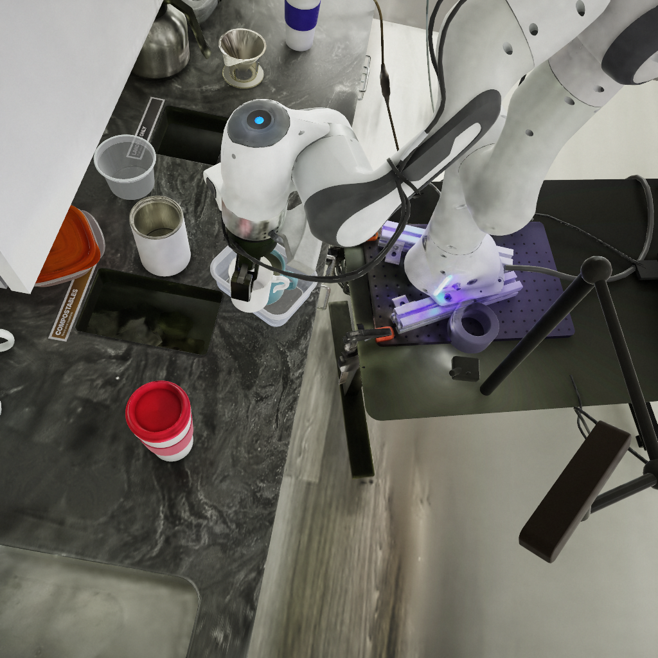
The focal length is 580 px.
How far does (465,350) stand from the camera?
1.263 metres

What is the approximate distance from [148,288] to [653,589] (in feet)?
5.771

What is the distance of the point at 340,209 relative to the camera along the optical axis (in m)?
0.665

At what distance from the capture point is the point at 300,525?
70.08 inches

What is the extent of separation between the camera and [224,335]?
3.576 feet

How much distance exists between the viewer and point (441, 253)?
3.778ft

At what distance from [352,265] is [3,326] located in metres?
0.716

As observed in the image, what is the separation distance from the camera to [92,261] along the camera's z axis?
1.070 m

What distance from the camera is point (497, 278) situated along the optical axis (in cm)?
128.7

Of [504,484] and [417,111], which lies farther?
[417,111]

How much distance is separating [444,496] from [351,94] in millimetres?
1237

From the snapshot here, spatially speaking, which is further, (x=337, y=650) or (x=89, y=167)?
(x=337, y=650)

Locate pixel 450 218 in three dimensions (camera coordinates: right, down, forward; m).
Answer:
(0.223, -0.203, 1.071)

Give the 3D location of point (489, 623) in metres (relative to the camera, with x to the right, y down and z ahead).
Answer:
(0.472, 0.868, 1.721)

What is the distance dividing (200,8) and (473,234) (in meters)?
0.856

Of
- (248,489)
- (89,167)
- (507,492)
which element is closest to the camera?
(248,489)

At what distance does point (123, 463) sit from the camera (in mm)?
968
